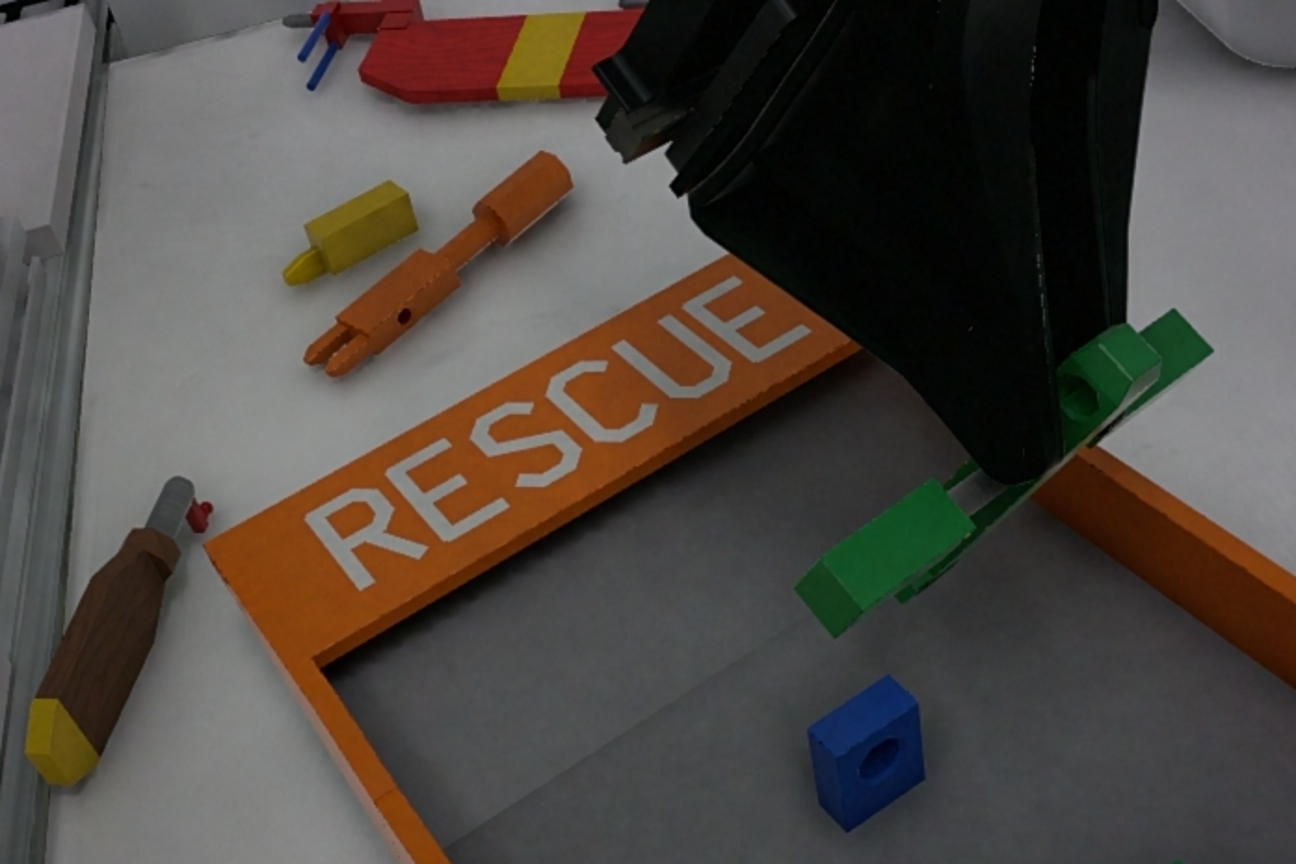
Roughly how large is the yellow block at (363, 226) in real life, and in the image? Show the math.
Actual size ≈ 4.9 cm
Edge pixels: (284, 268), (410, 202)
Size in the image = √((410 - 284)² + (268 - 202)²) = 142 px
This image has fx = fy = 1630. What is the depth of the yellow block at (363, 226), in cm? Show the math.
Distance from the camera = focal length × actual size / size in the image = 1630 × 4.9 / 142 = 56.2 cm
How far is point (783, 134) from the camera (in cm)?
27.6
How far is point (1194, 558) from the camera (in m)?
0.362
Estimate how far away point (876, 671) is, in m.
0.380
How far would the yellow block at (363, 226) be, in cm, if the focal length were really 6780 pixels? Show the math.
Distance from the camera = focal length × actual size / size in the image = 6780 × 4.9 / 142 = 234.0 cm
